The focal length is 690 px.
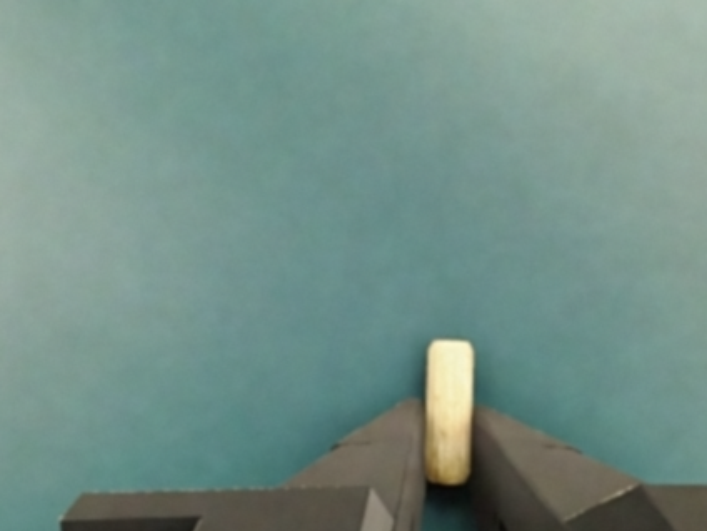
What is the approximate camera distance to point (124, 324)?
0.440 feet

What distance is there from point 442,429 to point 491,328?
0.022m

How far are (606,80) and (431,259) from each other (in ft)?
0.167

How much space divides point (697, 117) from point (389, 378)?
0.080m

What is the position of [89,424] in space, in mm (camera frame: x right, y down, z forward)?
(-49, 30, 132)

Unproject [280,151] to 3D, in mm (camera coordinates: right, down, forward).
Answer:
(-14, -23, 137)

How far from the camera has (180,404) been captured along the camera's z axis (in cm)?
13.1

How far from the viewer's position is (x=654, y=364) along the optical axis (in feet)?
0.414

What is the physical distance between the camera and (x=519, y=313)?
0.424ft

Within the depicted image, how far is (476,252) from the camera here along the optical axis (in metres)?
0.132

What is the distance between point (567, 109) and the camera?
135 millimetres

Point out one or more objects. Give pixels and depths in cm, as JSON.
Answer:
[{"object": "light wooden rod", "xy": [456, 376], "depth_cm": 12.1}]

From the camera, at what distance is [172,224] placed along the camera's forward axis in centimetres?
13.7

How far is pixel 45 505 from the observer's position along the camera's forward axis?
130mm
